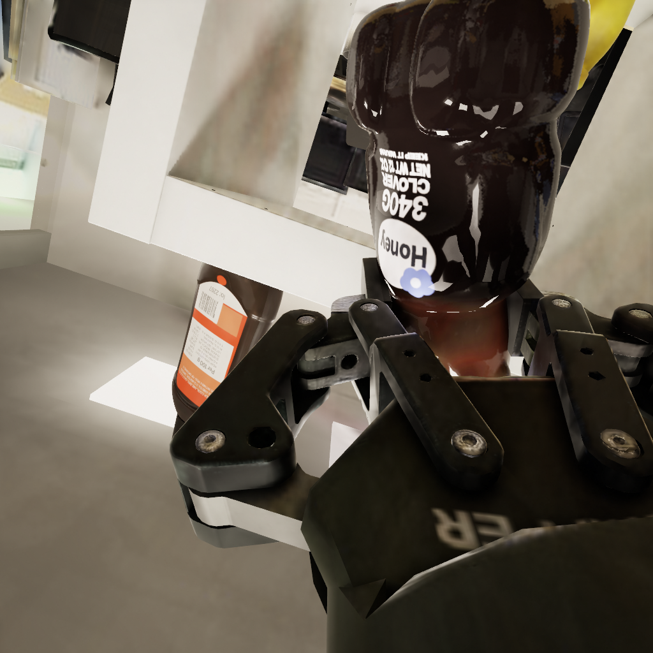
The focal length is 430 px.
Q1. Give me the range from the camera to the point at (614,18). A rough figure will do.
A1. 0.33 metres

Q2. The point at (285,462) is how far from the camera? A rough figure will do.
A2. 0.08 metres

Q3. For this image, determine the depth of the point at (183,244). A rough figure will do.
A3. 0.24 metres

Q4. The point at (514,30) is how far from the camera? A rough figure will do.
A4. 0.09 metres

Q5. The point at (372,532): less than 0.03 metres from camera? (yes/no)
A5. no

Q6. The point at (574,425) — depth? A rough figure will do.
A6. 0.08 metres

